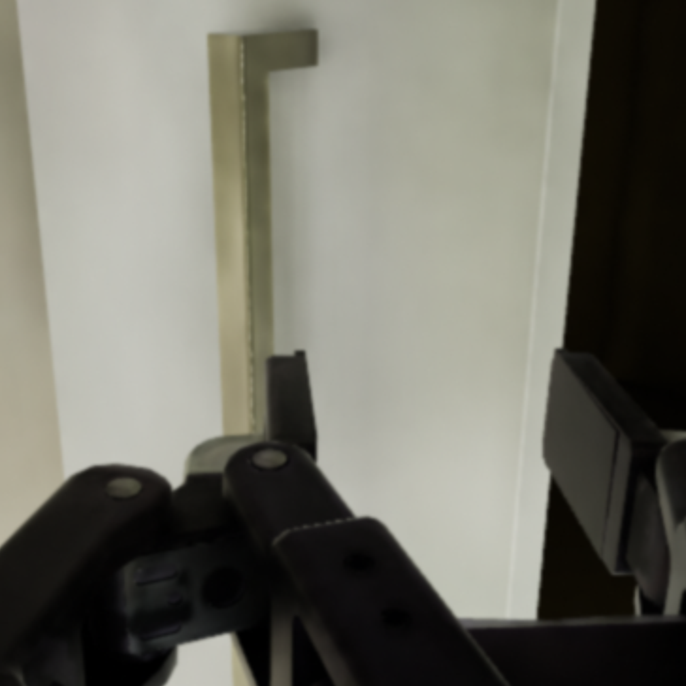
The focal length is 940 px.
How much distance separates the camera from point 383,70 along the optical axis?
0.804 feet

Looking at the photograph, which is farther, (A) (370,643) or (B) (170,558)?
(B) (170,558)

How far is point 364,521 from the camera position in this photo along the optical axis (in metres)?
0.100

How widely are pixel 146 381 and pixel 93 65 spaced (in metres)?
0.116

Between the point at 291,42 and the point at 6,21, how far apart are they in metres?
0.638

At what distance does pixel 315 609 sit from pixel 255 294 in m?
0.176

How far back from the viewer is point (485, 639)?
0.096 metres

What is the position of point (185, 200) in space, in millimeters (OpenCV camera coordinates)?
(-52, -47, 308)

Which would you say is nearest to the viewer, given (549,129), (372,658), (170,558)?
(372,658)

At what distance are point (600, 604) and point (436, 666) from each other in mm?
457

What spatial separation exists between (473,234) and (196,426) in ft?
0.467

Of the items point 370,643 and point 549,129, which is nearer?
point 370,643

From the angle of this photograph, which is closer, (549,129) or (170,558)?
(170,558)

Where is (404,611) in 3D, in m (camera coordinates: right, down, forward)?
(0.005, 0.024, 0.087)

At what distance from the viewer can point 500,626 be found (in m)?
0.098

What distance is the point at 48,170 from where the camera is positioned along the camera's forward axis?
352 mm

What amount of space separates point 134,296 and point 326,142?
112 millimetres

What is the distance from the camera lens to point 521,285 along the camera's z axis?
23.8 cm

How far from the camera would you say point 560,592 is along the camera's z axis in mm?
513

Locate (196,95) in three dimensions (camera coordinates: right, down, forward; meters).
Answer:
(-0.046, -0.078, 0.291)

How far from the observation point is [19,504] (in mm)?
929

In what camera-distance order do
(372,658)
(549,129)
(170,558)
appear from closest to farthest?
(372,658)
(170,558)
(549,129)

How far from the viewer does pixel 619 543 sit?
0.458 ft
